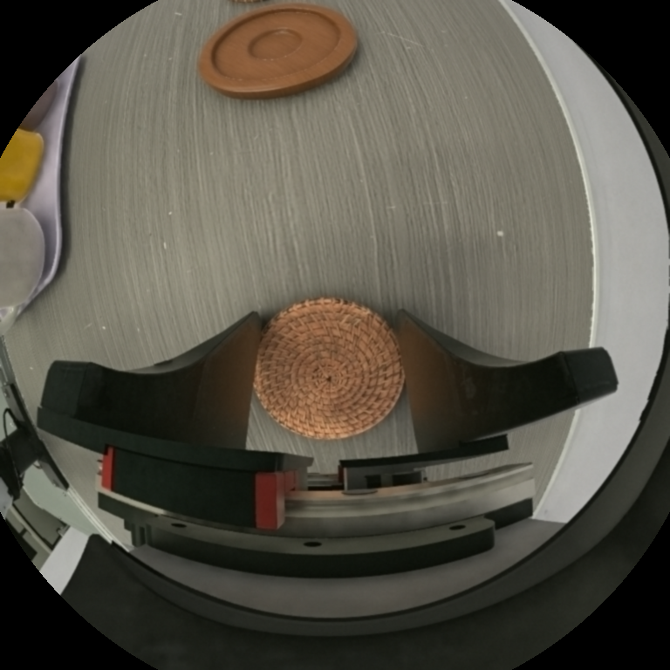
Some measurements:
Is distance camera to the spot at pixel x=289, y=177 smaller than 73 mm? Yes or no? No
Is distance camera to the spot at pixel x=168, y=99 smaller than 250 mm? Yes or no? Yes
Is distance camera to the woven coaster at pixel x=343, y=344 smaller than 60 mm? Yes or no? No
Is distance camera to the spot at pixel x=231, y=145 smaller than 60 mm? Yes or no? No
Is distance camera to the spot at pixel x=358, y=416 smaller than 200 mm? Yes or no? Yes
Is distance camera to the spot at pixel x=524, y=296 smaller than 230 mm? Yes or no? Yes
